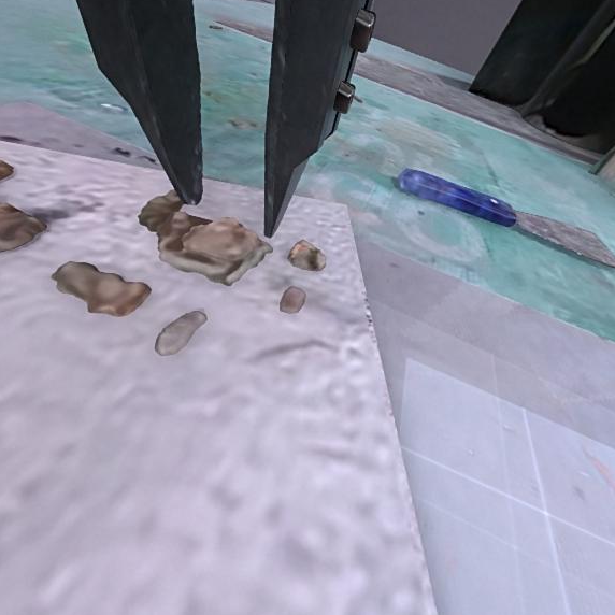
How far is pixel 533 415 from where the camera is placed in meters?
0.104

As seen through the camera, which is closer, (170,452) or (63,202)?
(170,452)

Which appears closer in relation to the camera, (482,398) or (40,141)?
(482,398)

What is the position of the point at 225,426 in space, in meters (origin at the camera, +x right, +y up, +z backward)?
(-0.024, -0.034, -0.070)

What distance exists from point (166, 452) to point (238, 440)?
1.8 cm

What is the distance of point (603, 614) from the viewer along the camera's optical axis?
0.071 meters

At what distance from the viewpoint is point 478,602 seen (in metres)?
0.067

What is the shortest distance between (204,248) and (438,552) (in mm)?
126

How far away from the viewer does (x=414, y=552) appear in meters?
0.064

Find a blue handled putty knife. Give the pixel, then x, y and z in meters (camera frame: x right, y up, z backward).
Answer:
[501,217], at (0.172, 0.080, -0.210)

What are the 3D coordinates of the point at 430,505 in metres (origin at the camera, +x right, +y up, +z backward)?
(0.039, -0.062, -0.077)

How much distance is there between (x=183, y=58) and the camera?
0.058 meters

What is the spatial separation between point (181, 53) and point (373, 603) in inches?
5.44

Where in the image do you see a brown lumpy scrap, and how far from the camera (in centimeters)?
(82, 280), 8.2 centimeters

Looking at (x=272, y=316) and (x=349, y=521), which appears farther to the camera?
(x=272, y=316)

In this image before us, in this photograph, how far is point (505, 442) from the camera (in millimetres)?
94

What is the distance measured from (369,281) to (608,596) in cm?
12.8

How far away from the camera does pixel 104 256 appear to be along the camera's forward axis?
9.4 centimetres

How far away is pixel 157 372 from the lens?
7.4 cm
